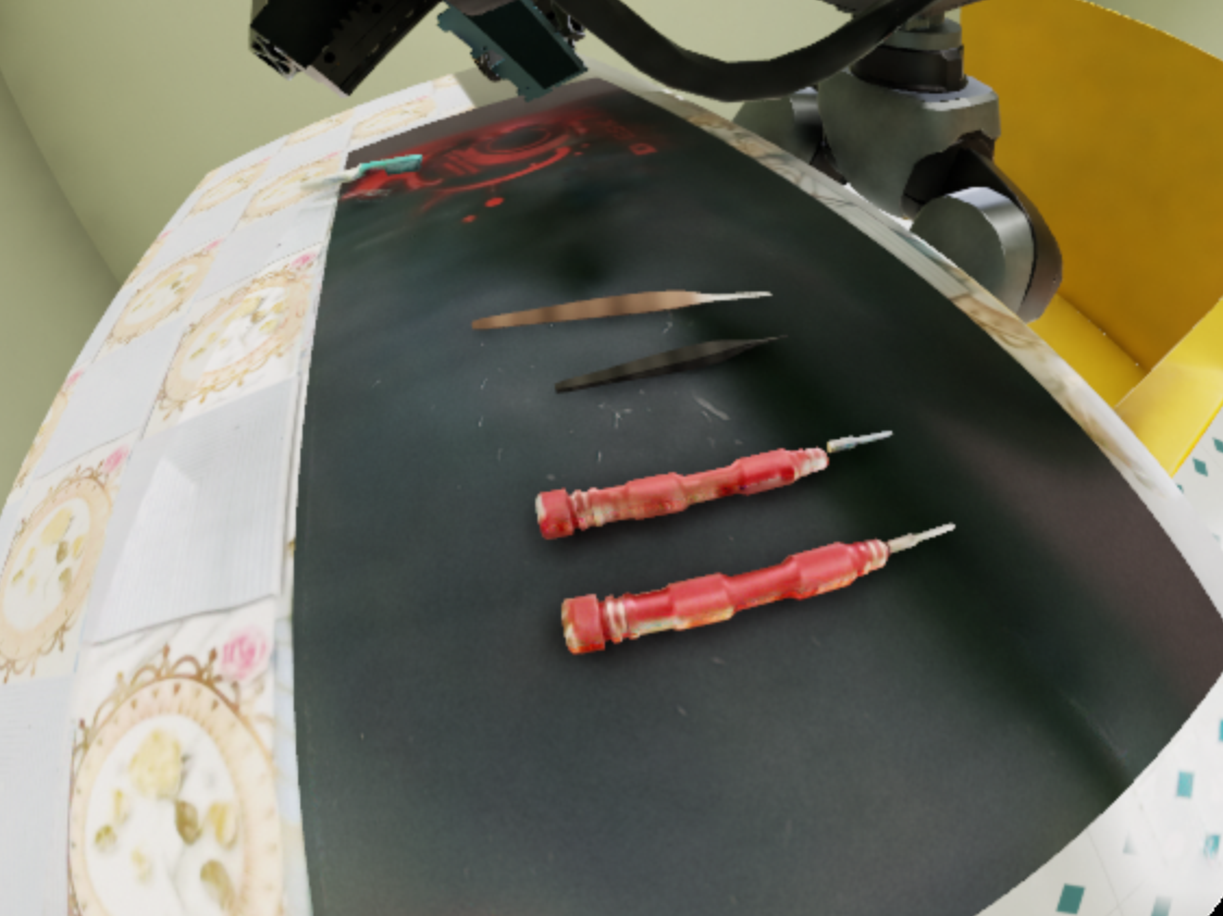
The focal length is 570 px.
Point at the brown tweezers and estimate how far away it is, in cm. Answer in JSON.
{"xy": [666, 299], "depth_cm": 24.4}
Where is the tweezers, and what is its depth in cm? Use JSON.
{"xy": [732, 349], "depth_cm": 21.3}
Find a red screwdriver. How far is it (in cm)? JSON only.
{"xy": [601, 619], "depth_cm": 14.7}
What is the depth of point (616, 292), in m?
0.262
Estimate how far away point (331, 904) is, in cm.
11.0
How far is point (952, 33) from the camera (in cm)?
24.8
